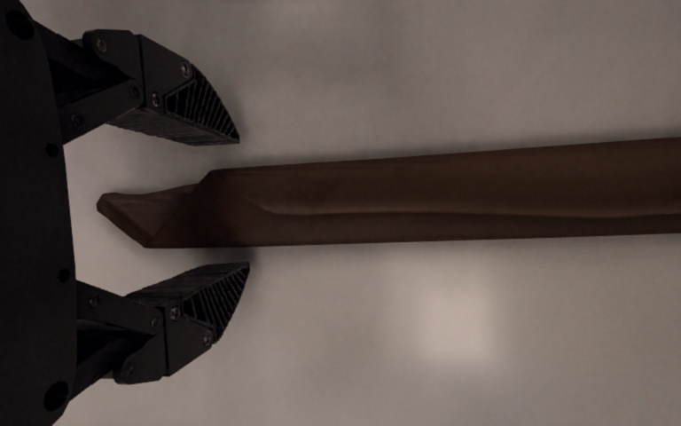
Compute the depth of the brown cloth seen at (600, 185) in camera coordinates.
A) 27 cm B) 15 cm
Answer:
B
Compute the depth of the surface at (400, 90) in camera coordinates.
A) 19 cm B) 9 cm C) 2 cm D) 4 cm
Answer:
A
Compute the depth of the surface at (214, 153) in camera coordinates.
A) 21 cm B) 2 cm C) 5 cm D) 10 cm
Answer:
A
